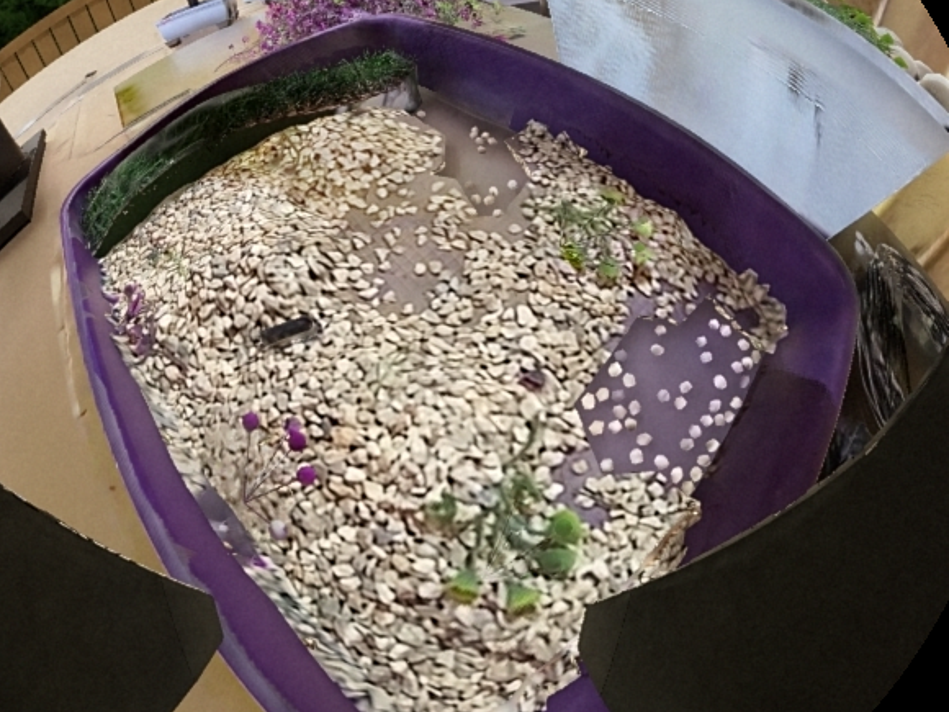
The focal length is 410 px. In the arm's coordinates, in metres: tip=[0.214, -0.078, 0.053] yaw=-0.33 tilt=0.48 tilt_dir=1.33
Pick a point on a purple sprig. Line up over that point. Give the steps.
Purple sprig: pixel (301, 473)
Where the gripper would land: (407, 589)
Gap right in the picture ≈ -0.030 m
Gap up in the picture ≈ 0.030 m
Picture right, in the arm's axes = (cos(yaw), sin(yaw)) = (cos(-0.33), sin(-0.33)) = (0.946, -0.324)
Picture up, in the arm's axes = (-sin(yaw), cos(yaw)) = (0.324, 0.946)
Move = gap right × picture right + gap up × picture up = -0.030 × (0.946, -0.324) + 0.030 × (0.324, 0.946) = (-0.019, 0.038) m
Target = tip + move = (0.214, -0.078) + (-0.019, 0.038) = (0.195, -0.040) m
Distance to move = √((-0.019)² + 0.038²) = 0.042 m
Lined up already (within 0.02 m)? 0.042 ≥ 0.02, so no
